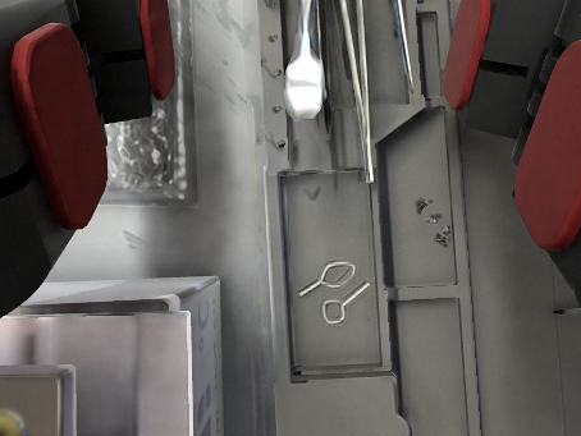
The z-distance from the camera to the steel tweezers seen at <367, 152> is 175 mm.
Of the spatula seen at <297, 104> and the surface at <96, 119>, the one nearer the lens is the surface at <96, 119>.
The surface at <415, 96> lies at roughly 182 mm from the camera.
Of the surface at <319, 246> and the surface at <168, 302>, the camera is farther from the surface at <319, 246>.
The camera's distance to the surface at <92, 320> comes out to 112 mm.
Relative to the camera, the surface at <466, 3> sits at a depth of 133 mm.
